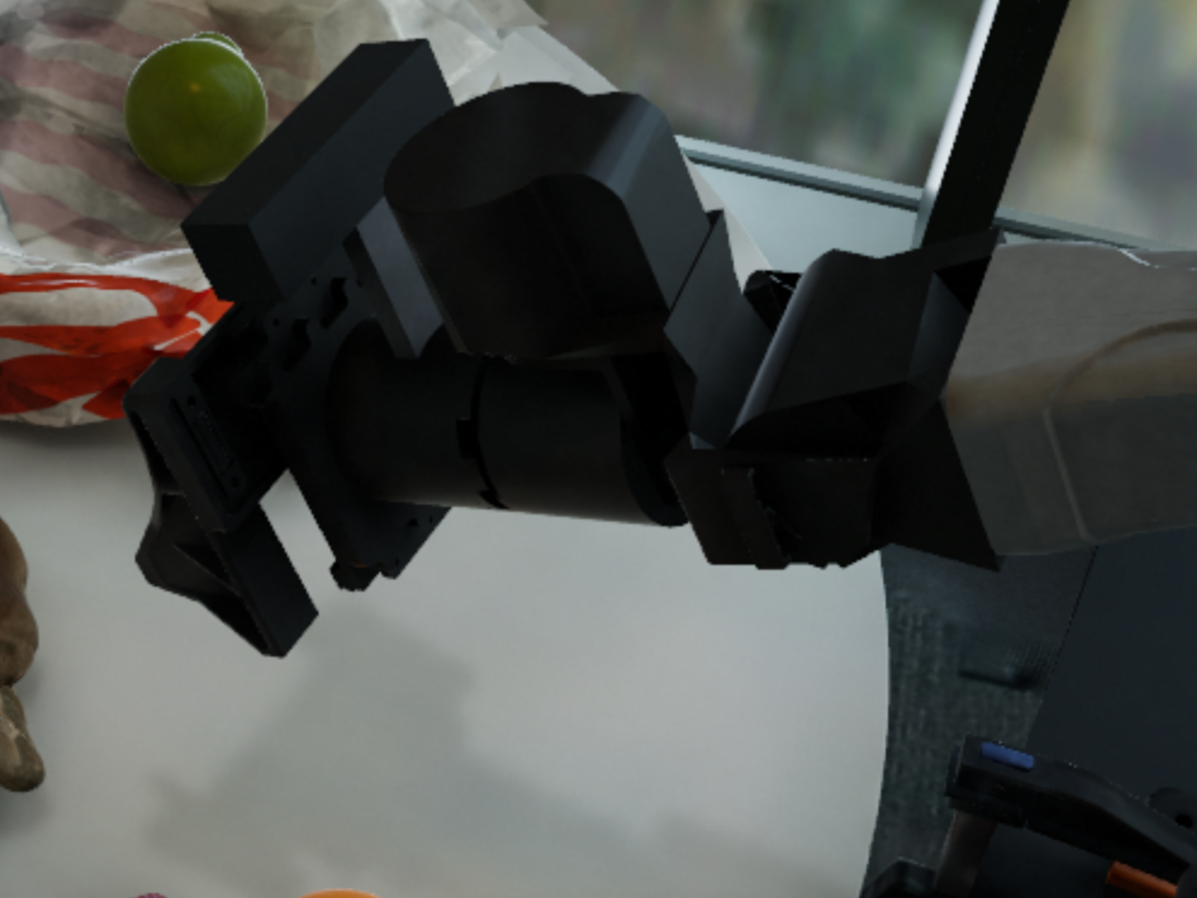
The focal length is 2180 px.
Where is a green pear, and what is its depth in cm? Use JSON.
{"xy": [179, 114], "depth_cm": 99.1}
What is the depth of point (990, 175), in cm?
195.8
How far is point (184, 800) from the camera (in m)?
0.82
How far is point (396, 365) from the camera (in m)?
0.62
